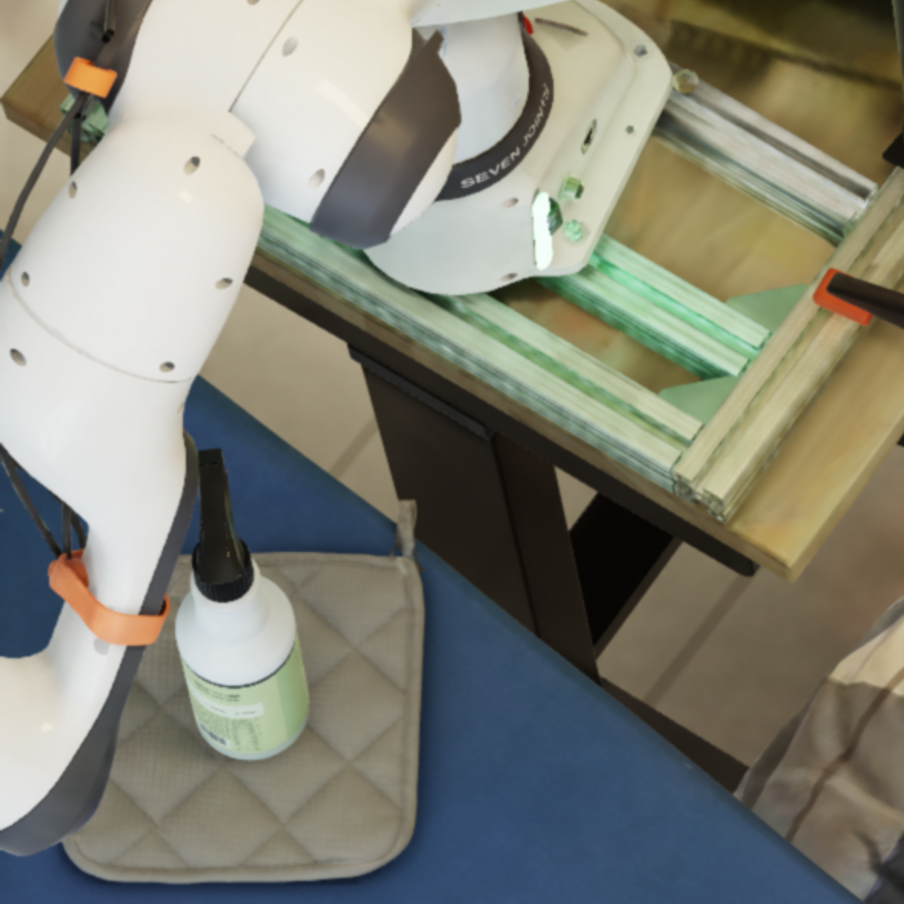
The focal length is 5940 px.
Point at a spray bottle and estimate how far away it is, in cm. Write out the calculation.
Pixel: (240, 686)
Opposite edges: (184, 672), (301, 651)
Apparent span = sqrt((301 - 184)**2 + (672 - 651)**2) = 119 px
True span ~ 6.7 cm
Distance from the camera = focal length * true span / apparent span = 5940 * 6.7 / 119 = 334.4 cm
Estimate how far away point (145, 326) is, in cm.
297.9
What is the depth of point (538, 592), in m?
4.036
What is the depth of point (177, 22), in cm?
301.3
